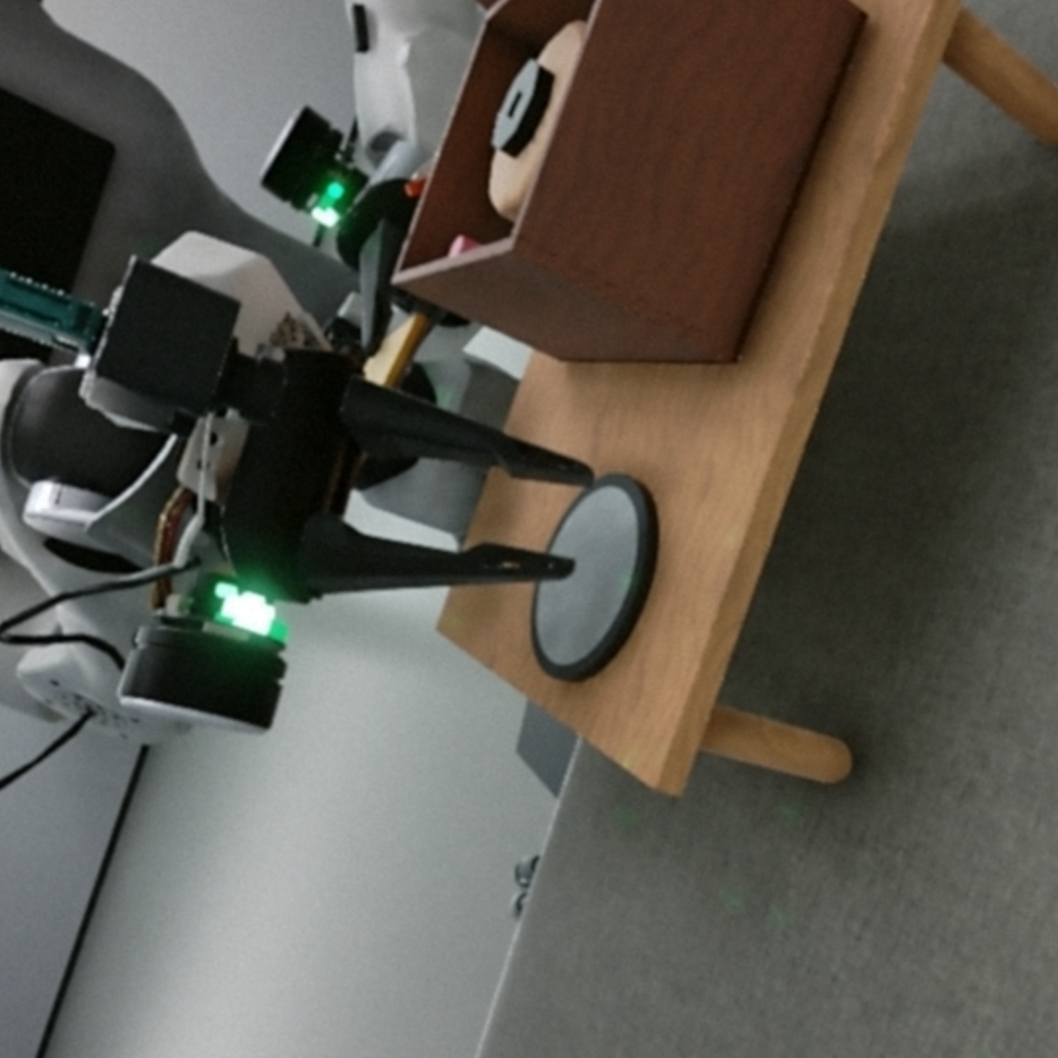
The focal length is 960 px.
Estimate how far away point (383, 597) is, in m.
2.103
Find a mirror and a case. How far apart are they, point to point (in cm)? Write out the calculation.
Mirror: pixel (605, 515), depth ~ 31.8 cm
Case: pixel (716, 67), depth ~ 25.9 cm
Difference in the image plane ~ 12.0 cm
Depth difference = 31.8 - 25.9 = 5.9 cm
Distance = sqrt(difference in the image plane**2 + depth difference**2) = sqrt(12.0**2 + 5.9**2) = 13.4 cm
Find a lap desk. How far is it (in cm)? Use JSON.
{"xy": [718, 519], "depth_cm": 27.0}
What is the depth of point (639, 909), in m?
0.386
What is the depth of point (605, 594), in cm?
30.2
